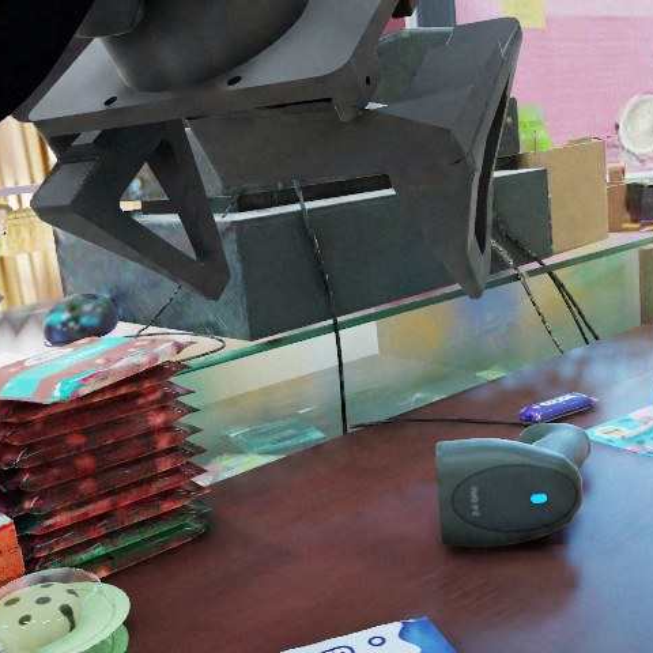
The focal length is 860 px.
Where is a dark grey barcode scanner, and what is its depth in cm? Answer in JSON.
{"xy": [546, 457], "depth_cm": 51.7}
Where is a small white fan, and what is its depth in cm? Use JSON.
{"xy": [638, 138], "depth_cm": 207.4}
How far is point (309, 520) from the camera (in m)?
0.605
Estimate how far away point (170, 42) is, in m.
0.208
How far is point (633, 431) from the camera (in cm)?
68.3
